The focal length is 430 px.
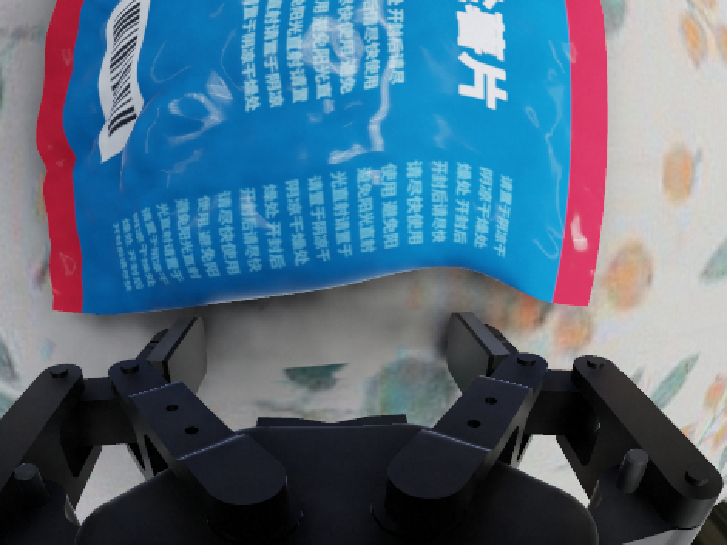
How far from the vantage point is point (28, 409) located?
0.07 meters

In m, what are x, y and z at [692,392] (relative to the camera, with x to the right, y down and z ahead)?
(0.174, 0.068, 0.179)

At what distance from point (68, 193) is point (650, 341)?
0.24m

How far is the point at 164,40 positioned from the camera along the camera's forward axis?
0.298 ft

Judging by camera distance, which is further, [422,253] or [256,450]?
[422,253]

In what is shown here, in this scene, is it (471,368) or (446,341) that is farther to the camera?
(446,341)

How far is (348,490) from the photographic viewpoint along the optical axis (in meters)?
0.07

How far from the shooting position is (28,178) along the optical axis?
122mm

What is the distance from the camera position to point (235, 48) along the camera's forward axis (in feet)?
0.31

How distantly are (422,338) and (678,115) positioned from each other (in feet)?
0.46

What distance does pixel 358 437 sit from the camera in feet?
0.26

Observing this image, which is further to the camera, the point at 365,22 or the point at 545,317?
the point at 545,317

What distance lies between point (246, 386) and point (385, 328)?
5.5cm

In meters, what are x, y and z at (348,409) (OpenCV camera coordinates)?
(-0.005, 0.052, 0.157)

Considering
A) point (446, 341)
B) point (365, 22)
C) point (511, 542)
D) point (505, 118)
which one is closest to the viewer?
point (511, 542)

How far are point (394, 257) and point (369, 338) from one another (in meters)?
0.04

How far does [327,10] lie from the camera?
94 mm

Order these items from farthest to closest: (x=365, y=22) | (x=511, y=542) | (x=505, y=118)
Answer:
(x=505, y=118) → (x=365, y=22) → (x=511, y=542)

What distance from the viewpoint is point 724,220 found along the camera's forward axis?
15.4cm

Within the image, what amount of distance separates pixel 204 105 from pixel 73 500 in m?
0.10

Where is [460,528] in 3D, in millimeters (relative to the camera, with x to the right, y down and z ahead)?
(15, 39, 57)

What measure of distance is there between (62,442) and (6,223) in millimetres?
93

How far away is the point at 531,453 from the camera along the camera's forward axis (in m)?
0.17
